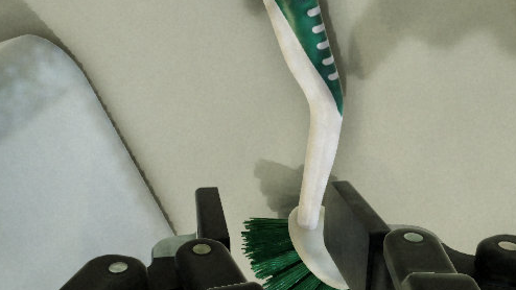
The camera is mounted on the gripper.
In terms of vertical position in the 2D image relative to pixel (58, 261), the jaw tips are further up.
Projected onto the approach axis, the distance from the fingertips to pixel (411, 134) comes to 3 cm.
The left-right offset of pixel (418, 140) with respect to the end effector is 6 cm right.
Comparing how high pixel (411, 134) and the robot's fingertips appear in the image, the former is higher.
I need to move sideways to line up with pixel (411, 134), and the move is 5 cm right.
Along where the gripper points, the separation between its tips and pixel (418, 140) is 3 cm.
